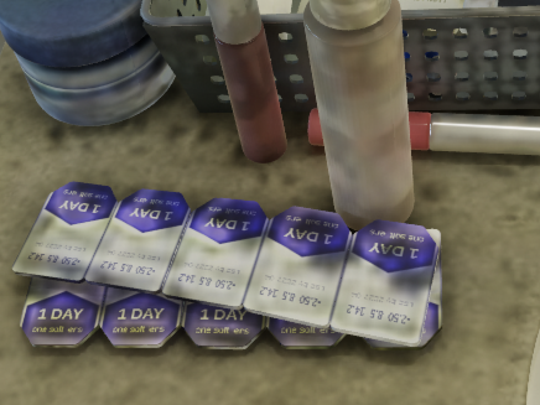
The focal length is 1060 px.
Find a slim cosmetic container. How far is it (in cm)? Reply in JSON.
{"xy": [264, 113], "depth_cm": 38.4}
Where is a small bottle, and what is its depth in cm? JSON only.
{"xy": [346, 108], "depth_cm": 32.6}
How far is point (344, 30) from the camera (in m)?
0.305
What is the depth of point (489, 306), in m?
0.352
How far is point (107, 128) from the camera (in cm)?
43.1
